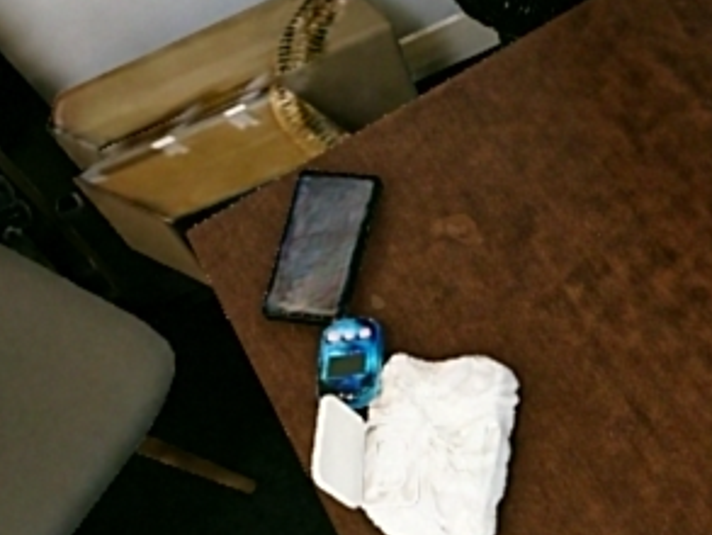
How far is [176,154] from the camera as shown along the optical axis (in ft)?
5.645

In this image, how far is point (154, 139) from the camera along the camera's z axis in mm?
1743

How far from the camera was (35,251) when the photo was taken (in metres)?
1.595

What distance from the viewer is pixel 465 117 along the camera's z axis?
3.647 ft

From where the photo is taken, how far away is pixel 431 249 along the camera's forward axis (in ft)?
3.452

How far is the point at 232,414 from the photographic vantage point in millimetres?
1875

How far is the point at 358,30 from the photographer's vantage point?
1.724 metres

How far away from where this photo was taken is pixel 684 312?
0.959 meters

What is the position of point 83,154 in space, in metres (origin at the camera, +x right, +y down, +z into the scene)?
(-0.387, -0.158, 1.796)

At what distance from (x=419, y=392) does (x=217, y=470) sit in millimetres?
833

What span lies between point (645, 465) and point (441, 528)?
16.4 centimetres

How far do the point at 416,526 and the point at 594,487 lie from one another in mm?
140

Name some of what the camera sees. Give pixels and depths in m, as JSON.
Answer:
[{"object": "smartphone", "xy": [334, 268], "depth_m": 1.052}, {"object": "taped carton", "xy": [215, 71], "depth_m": 1.756}]

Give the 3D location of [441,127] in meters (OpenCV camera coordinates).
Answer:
(0.078, -0.126, 1.114)
